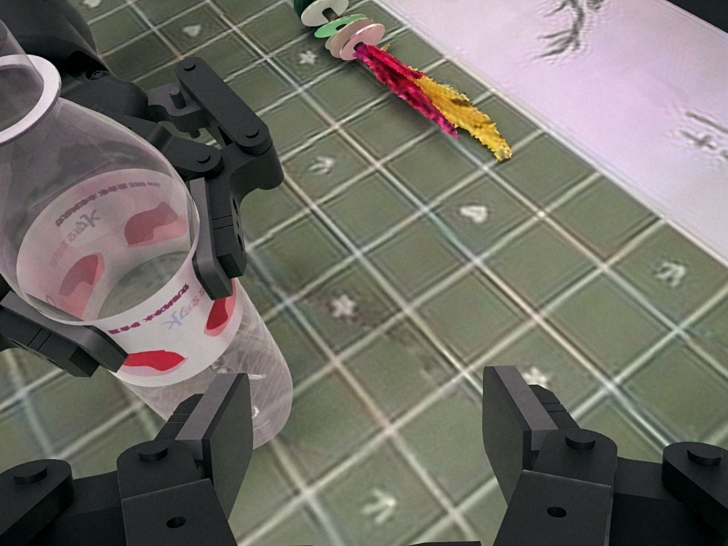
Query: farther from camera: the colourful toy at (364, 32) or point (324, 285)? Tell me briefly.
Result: The colourful toy at (364, 32) is further away.
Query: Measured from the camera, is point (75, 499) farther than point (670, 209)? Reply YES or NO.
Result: NO
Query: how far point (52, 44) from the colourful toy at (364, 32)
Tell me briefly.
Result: I get 23.9 cm.
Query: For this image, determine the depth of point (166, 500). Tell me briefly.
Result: Around 8.6 cm.
